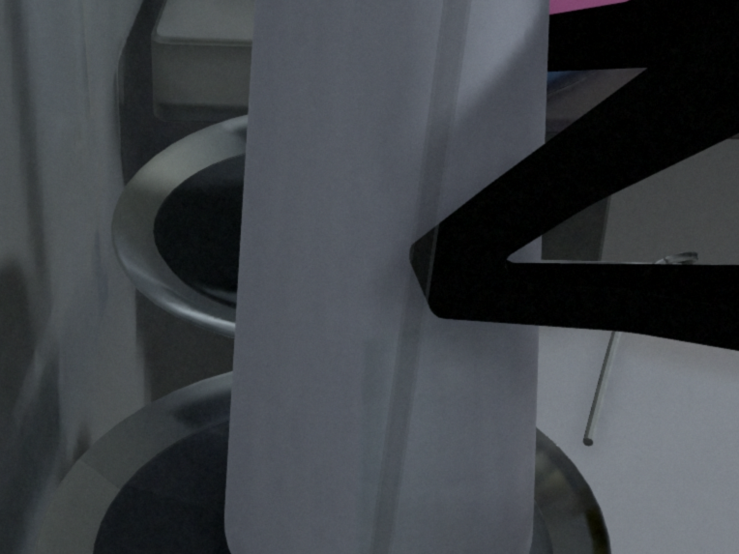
Roughly how far is the point at 365,157 from the point at 729,0 in the actual scene?
[a] 52.7 centimetres
[b] 10.6 centimetres
[c] 18.1 centimetres
[d] 30.9 centimetres
b
Please tell me the depth of the point at 690,287 as seen from the camera.
[a] 8.5 centimetres
[b] 24.1 centimetres
[c] 14.3 centimetres
b
How far away does the point at 238,384 sit from the point where this was shot?
[a] 7.3 centimetres
[b] 30.0 centimetres
[c] 60.9 centimetres
[d] 14.8 centimetres
b
Which is at a greater distance from the camera, the point at 729,0 or the point at 384,207?
[a] the point at 729,0
[b] the point at 384,207
a
